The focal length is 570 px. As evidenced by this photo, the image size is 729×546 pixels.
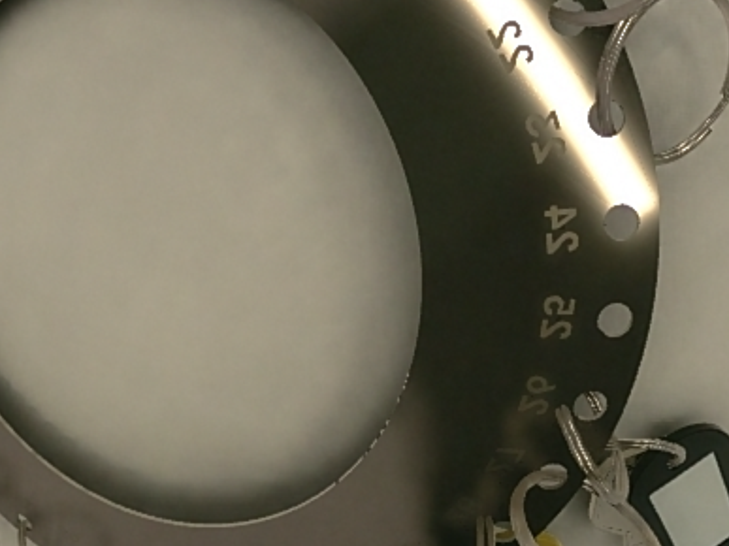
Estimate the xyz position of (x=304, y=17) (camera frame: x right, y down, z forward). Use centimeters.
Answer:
(-0.8, -3.3, 7.0)

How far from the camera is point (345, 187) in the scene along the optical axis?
77mm

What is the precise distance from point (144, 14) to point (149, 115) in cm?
1.5

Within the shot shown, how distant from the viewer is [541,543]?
8.7 cm

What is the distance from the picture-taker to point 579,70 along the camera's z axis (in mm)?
54

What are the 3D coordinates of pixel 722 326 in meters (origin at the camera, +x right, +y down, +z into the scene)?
(0.058, 0.009, 0.080)

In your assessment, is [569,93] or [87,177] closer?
[569,93]

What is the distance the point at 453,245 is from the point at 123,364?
6.1 cm

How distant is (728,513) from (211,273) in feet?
0.339

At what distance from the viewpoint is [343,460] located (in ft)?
0.305

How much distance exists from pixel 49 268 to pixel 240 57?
0.155 ft

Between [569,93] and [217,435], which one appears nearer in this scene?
[569,93]

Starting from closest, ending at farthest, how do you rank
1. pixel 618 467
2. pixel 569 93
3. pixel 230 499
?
1. pixel 569 93
2. pixel 618 467
3. pixel 230 499

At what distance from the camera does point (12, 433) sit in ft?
0.286

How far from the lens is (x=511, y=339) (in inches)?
2.52

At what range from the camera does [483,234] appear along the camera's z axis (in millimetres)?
61

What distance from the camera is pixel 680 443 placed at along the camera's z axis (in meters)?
0.079

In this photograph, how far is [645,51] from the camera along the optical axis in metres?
0.067

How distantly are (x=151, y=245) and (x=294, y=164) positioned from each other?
0.026 metres

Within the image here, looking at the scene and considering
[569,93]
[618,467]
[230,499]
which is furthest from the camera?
[230,499]

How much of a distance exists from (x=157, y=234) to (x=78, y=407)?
1.56 inches

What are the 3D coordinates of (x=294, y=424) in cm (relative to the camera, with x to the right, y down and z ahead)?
(-1.2, 2.5, 9.1)
